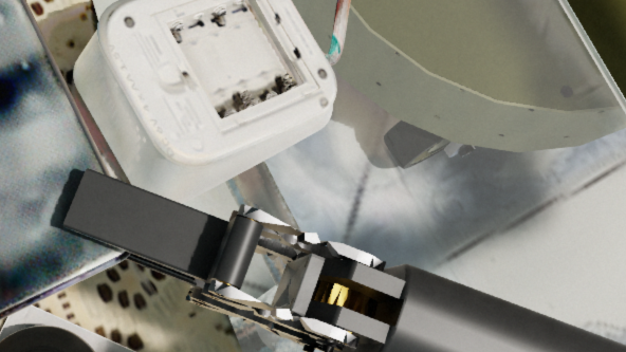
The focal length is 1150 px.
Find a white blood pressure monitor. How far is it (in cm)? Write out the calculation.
Position in the image: (221, 35)
Endpoints: (100, 130), (302, 19)
Apparent size = sqrt((302 - 100)^2 + (130 - 19)^2) = 230 px
Actual size ≈ 12.2 cm
Depth = focal length * actual size / apparent size = 1150 * 12.2 / 230 = 61.0 cm
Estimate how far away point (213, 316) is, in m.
0.609
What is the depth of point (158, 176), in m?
0.580
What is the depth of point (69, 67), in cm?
63.5
